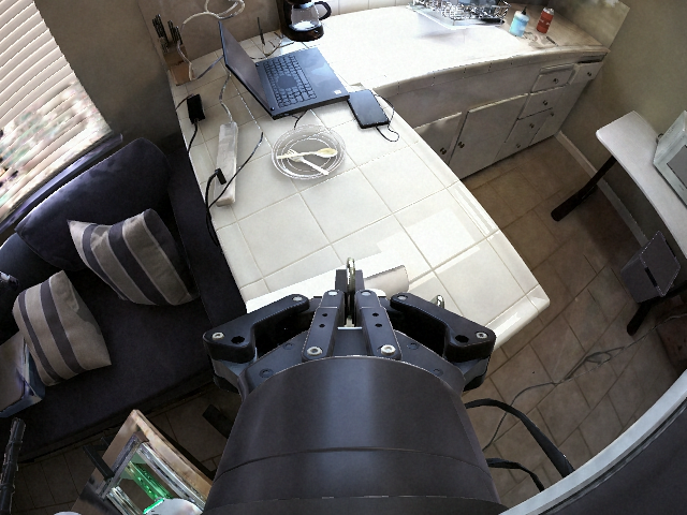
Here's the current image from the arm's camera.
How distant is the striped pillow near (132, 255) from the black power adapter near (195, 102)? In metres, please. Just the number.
0.518
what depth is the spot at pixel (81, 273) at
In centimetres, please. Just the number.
117.2
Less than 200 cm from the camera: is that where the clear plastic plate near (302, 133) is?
Yep.
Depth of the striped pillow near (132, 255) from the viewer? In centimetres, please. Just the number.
85.8
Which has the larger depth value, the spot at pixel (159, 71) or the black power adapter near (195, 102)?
spot at pixel (159, 71)
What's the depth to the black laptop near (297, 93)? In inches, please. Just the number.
32.7
